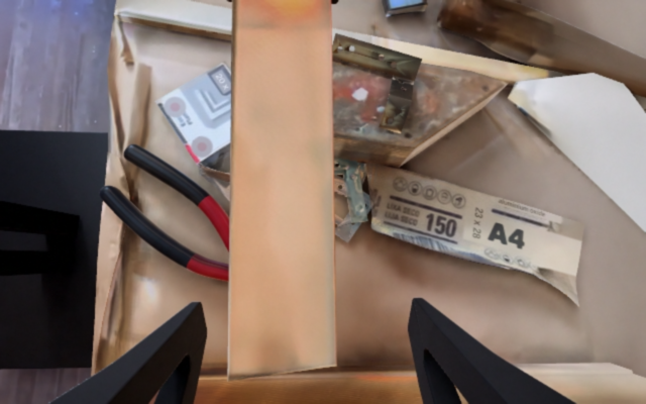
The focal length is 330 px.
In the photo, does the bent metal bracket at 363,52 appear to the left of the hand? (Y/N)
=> N
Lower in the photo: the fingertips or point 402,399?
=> point 402,399
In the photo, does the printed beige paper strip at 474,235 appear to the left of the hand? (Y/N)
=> N
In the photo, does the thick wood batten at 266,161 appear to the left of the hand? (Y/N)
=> Y
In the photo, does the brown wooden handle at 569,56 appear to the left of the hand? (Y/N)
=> N
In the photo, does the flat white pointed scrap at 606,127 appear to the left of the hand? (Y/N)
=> N
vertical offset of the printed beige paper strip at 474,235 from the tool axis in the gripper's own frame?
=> 6.1 cm down
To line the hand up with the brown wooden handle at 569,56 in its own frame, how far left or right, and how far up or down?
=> 21.3 cm to the right, 6.2 cm up
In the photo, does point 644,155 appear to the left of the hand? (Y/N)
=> N
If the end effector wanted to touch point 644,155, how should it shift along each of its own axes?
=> 27.7 cm to the right, 1.1 cm down, 17.5 cm forward
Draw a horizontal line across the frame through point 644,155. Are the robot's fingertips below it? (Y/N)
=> Y
